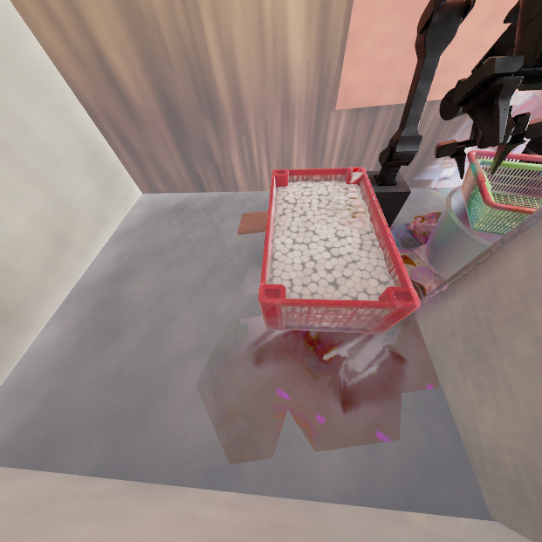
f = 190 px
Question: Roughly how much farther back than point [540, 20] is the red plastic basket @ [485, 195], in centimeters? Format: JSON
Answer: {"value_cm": 17.8}

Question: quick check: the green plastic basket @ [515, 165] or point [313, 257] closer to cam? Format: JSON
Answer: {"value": "point [313, 257]"}

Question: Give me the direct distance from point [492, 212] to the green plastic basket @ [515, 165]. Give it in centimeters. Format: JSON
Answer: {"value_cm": 23.9}

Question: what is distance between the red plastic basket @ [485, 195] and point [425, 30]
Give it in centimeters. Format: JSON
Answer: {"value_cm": 41.6}

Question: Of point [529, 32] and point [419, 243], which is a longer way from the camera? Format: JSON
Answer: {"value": "point [419, 243]"}

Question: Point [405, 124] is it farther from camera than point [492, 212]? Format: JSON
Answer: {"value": true}

